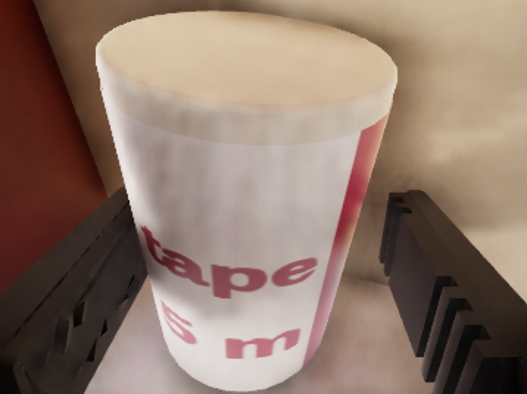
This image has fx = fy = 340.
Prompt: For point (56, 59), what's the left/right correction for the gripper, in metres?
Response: left by 0.05

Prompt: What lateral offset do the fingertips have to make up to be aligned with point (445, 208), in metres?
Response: right by 0.04

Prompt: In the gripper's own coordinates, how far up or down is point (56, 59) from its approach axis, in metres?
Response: up by 0.03

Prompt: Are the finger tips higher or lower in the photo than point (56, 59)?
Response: lower

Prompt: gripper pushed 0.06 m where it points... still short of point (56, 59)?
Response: no

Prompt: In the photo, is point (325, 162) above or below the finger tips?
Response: above

